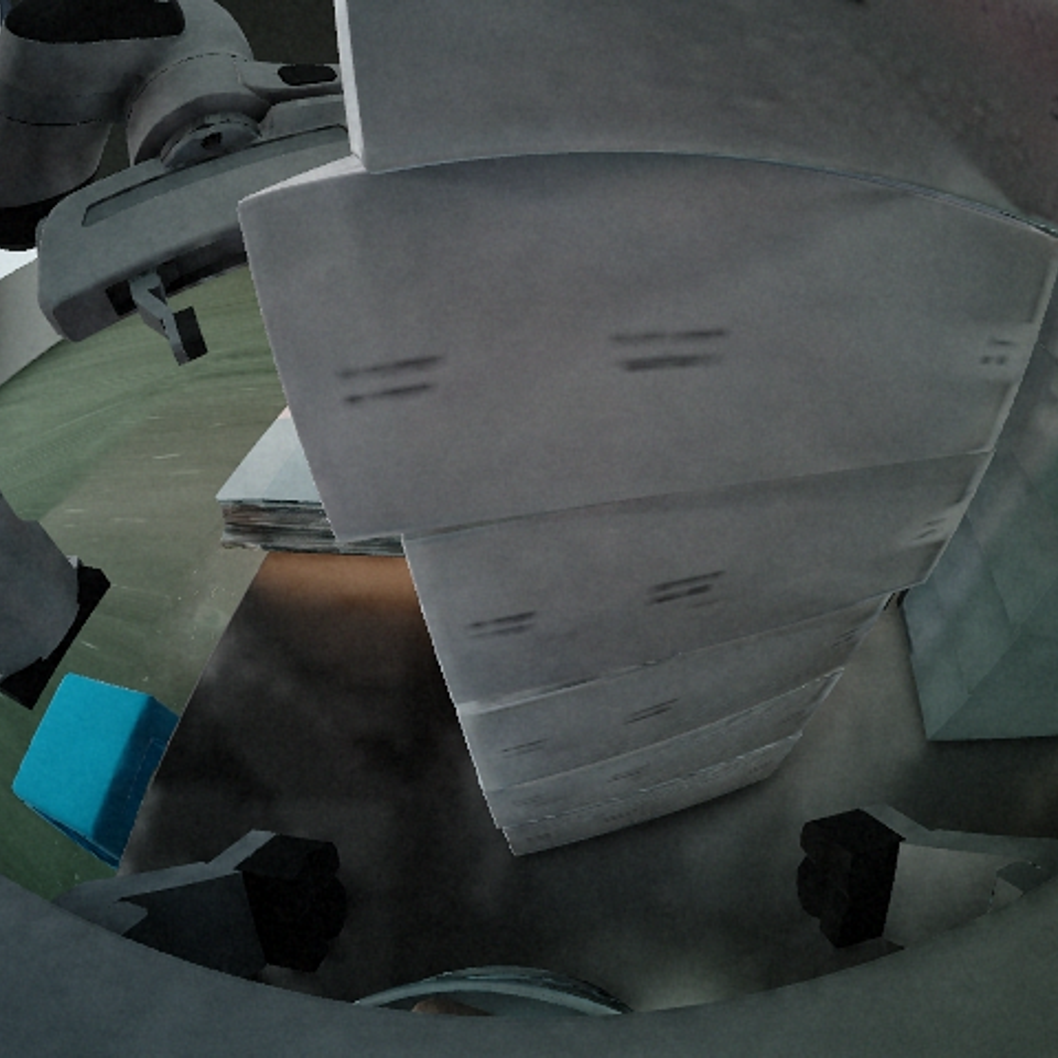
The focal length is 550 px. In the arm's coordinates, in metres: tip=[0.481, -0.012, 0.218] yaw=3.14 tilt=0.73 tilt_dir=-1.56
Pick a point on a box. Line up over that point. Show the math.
Box: at (541, 724)
Where the gripper would land: (574, 952)
Offset right in the image ≈ -0.007 m
Offset up in the image ≈ 0.062 m
Image right, in the arm's axes = (cos(yaw), sin(yaw)) = (cos(3.14), sin(3.14)) = (-1.000, 0.002)
Image up, in the arm's axes = (-sin(yaw), cos(yaw)) = (-0.002, -1.000)
Move = offset right * image right + offset up * image up = -0.007 * (-1.000, 0.002) + 0.062 * (-0.002, -1.000) = (0.007, -0.062) m
Target = tip + move = (0.481, -0.012) + (0.007, -0.062) = (0.488, -0.074) m
Distance to move = sqrt(0.007^2 + (-0.062)^2) = 0.062 m
Lined up to begin with (within 0.02 m)? 0.062 >= 0.02, so no
